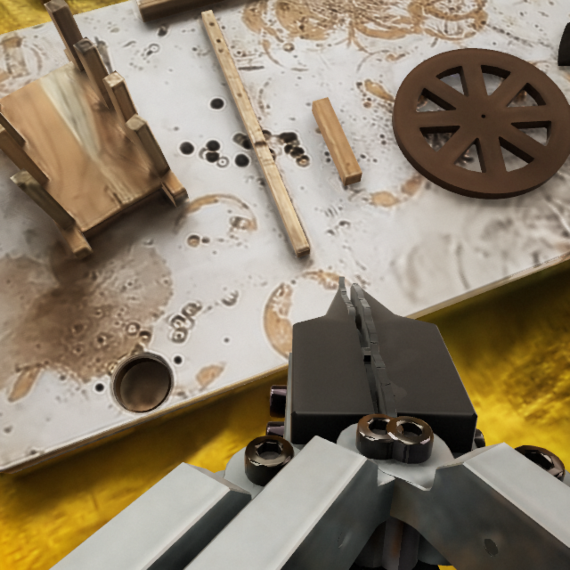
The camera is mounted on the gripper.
(1) How far do I shift left or right to line up with the brown spoked wheel at pixel <474, 118>? (Unit: mm) Digits only. Count left as positive.
Solution: -112
(2) Work out how the tool tip must move in its own frame to touch the thin stick at pixel <237, 89>. (Unit: mm) Digits only. Positive means left and down and forward.
Solution: +62, -32, +301
(3) whats the distance to the spot at <455, 230> from the gripper fingers
(Unit: mm) Digits only.
Solution: 253
(4) you're the gripper. is the short wooden block less than 200 millimeters from your fingertips? True or false?
Solution: false
(5) Side offset from my fingertips to the spot at <442, 61>? (Unit: mm) Digits only. Use signs: + is left.
Solution: -93
(6) You're looking through the wrist camera. How would you move to aim straight at the spot at <424, 26>? (Unit: mm) Digits only. Count left and down as positive.
Solution: -85, -77
